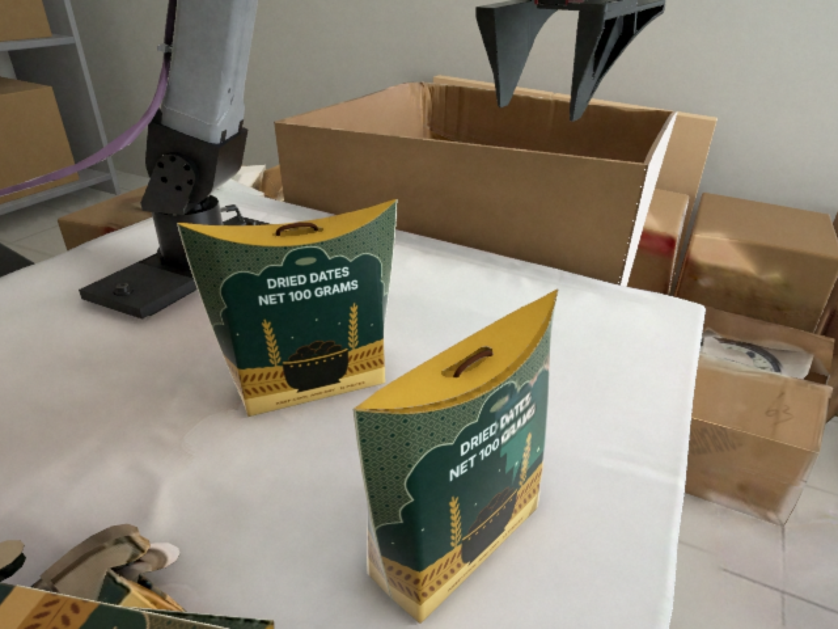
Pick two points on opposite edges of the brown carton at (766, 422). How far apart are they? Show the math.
Real size ~ 44.7 cm
Edge pixels: (743, 513), (791, 327)
Size in pixels = sqrt((791 - 743)**2 + (513 - 327)**2) = 192 px
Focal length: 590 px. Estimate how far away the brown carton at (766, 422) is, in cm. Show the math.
Distance = focal length * real size / size in pixels = 590 * 44.7 / 192 = 137.4 cm
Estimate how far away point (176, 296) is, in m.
0.56
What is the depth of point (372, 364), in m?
0.47
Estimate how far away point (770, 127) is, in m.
1.78
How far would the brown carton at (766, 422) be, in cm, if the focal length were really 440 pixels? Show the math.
Distance = focal length * real size / size in pixels = 440 * 44.7 / 192 = 102.4 cm
